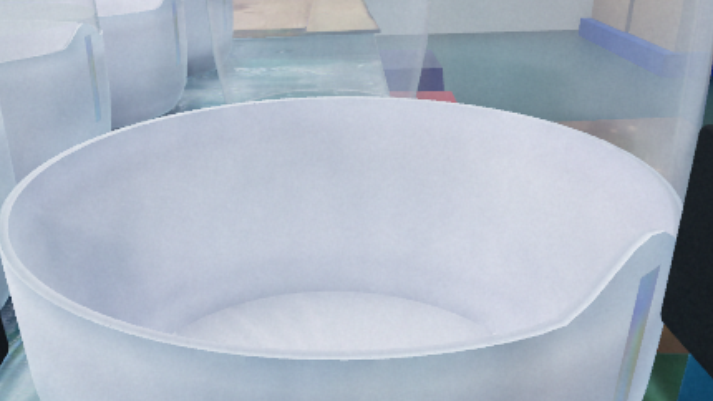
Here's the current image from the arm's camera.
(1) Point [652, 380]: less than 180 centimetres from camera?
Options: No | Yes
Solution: Yes
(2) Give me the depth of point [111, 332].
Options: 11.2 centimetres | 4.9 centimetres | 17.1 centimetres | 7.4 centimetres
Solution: 11.2 centimetres
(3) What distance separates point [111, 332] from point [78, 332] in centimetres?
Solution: 0.9 centimetres.
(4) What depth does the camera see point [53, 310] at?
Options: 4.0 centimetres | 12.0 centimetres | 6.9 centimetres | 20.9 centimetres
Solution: 12.0 centimetres
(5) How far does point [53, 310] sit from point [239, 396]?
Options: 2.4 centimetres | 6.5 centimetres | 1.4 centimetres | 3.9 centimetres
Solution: 3.9 centimetres
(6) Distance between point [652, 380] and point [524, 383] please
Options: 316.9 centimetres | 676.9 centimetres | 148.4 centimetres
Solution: 148.4 centimetres
